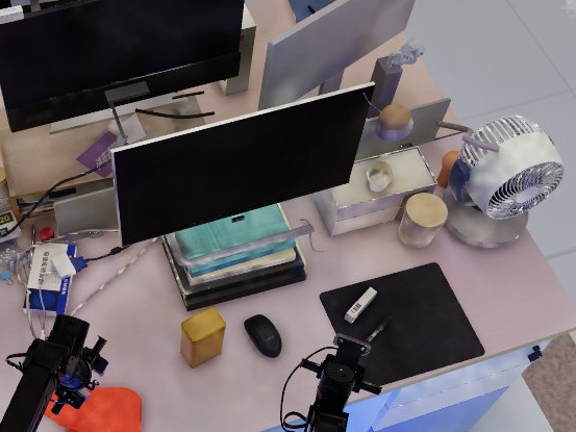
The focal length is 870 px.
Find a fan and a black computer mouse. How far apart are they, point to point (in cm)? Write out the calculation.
Fan: at (502, 212), depth ≈ 195.1 cm
Black computer mouse: at (268, 333), depth ≈ 190.7 cm
Gap across the image ≈ 59.4 cm
Depth gap = 195.1 - 190.7 = 4.4 cm
Distance = sqrt(gap across the image^2 + depth gap^2) = sqrt(59.4^2 + 4.4^2) = 59.6 cm
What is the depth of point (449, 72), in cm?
332.8
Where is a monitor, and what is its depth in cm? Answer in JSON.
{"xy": [150, 194], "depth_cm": 170.9}
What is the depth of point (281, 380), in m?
1.90
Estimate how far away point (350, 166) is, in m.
1.86
